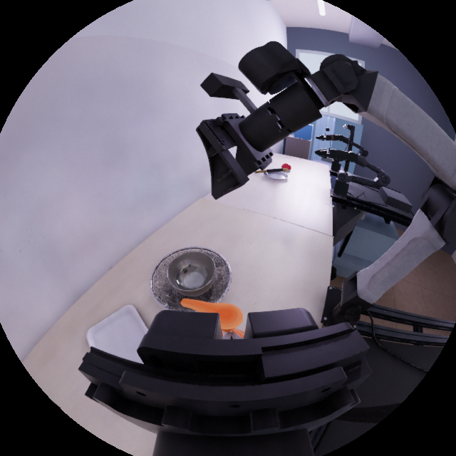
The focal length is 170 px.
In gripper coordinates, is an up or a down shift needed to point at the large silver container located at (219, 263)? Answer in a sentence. In the gripper's own frame, pointing straight at the large silver container located at (219, 263) requires the gripper to move down.
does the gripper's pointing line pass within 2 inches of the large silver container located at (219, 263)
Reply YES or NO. NO
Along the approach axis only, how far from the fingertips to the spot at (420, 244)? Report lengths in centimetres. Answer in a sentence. Along where the gripper points, the separation between its tips and the spot at (420, 244) is 2.2 centimetres.
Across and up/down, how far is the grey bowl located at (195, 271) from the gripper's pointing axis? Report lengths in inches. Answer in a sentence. In the gripper frame, pointing the fingers straight at the grey bowl located at (195, 271) calls for a shift of 3.9 inches left and 4.4 inches down.
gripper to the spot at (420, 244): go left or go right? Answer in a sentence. Horizontally, the spot at (420, 244) is offset from the gripper to the right.
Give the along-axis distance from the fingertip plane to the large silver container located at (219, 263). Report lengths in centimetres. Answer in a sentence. The axial distance from the jaws to the large silver container located at (219, 263) is 33.2 centimetres.
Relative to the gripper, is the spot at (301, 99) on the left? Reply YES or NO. NO
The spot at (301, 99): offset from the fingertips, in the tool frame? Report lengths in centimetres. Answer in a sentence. In the end effector's own frame, reaching the spot at (301, 99) takes a move of 8.1 centimetres right, 23.6 centimetres up and 6.7 centimetres forward.
